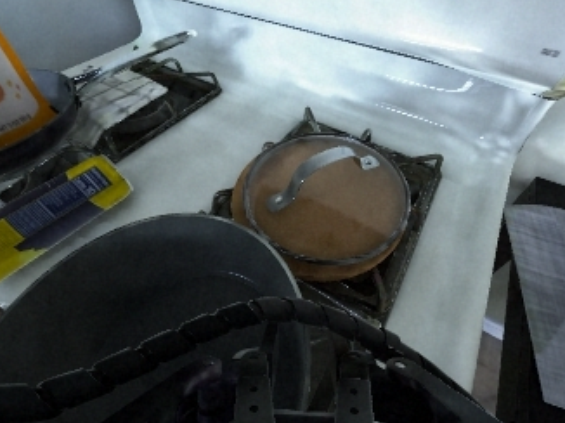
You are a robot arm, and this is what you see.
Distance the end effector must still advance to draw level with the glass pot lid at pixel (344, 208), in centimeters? about 8.1 cm
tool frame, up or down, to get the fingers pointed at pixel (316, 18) up
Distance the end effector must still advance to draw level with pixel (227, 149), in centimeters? about 22.2 cm
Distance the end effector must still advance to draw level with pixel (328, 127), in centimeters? about 24.8 cm
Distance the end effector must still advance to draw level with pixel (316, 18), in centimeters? about 16.6 cm
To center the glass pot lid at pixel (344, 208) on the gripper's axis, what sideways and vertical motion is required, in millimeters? right: 37 mm, up: 76 mm
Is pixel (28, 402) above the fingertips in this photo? no
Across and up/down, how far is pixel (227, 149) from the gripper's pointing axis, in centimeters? left: 10.9 cm, up: 15.8 cm
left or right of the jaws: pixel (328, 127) right
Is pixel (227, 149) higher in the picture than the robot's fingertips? yes
